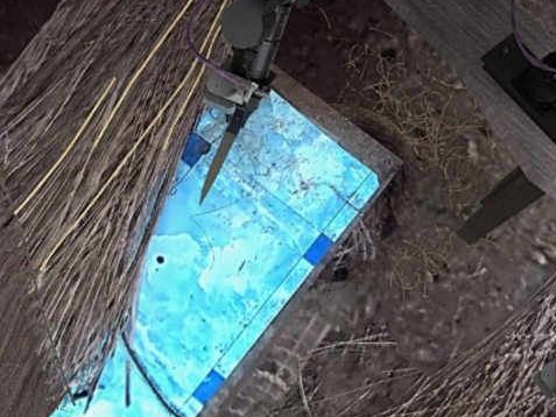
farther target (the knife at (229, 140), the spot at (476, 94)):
spot at (476, 94)
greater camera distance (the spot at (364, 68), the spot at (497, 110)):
spot at (364, 68)
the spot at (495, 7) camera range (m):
1.3
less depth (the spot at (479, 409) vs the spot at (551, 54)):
spot at (551, 54)
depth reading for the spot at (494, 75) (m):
1.3
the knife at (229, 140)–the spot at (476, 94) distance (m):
0.5
